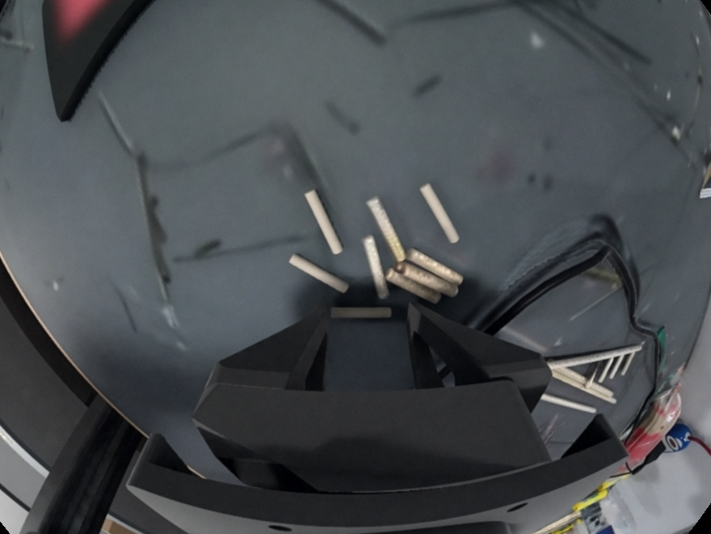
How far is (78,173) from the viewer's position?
105mm

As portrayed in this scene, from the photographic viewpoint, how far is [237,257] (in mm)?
129

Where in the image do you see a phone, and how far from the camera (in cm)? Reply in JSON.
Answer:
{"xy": [94, 41], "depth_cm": 7.0}

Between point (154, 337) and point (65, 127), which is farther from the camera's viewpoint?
point (154, 337)

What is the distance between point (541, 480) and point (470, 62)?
0.426ft

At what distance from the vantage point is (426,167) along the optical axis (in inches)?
4.42

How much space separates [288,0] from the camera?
0.263 ft

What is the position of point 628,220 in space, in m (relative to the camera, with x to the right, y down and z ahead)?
(0.158, -0.025, 0.122)

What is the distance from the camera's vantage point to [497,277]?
13.6 centimetres

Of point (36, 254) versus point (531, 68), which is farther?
point (36, 254)

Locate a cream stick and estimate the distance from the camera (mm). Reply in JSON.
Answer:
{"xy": [595, 358], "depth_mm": 159}

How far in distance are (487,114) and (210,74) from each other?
0.112m

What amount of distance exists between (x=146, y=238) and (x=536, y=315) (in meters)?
0.211

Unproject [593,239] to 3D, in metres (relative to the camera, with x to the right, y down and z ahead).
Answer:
(0.129, -0.014, 0.127)

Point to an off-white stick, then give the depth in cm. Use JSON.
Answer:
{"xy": [313, 197], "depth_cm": 11.3}

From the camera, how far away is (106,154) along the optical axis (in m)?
0.102

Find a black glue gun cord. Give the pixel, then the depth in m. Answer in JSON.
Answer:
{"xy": [553, 283], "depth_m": 0.112}

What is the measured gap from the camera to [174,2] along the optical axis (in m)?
0.074

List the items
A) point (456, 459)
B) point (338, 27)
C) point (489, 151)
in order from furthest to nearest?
1. point (489, 151)
2. point (338, 27)
3. point (456, 459)

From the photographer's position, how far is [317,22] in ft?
0.280
